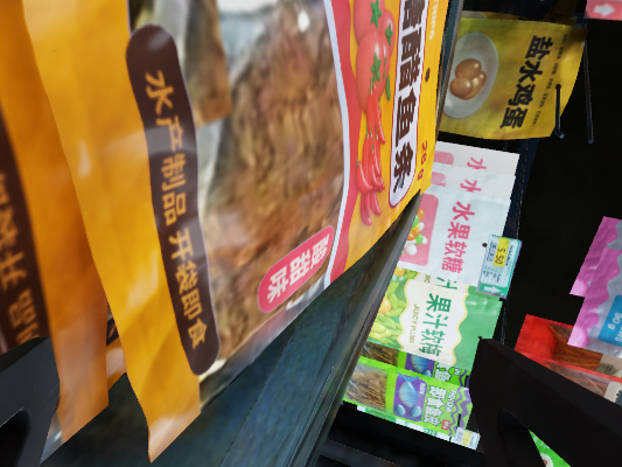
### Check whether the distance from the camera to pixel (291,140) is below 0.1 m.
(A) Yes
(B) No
(B) No

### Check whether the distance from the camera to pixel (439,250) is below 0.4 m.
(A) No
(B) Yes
(A) No

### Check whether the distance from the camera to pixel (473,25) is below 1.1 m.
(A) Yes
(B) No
(A) Yes

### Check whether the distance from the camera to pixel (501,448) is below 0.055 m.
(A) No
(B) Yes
(A) No

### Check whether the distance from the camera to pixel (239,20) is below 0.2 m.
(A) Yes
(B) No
(A) Yes

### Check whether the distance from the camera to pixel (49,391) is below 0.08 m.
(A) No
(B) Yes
(A) No

